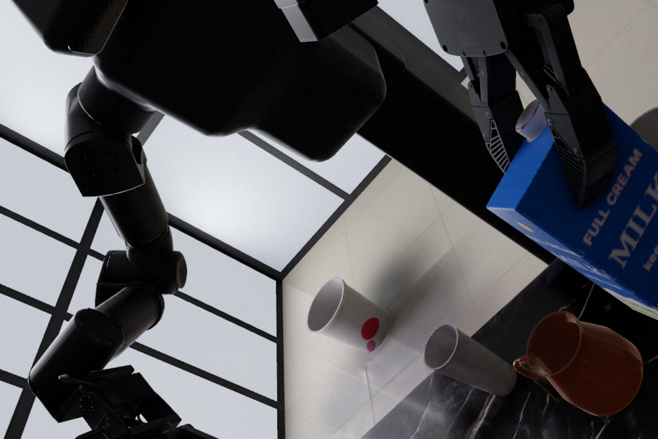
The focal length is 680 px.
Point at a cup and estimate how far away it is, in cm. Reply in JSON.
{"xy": [459, 352], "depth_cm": 89.6}
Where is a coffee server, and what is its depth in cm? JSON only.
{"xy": [611, 381], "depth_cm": 77.4}
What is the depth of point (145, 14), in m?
0.821
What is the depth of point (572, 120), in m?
0.412
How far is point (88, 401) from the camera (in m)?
0.869
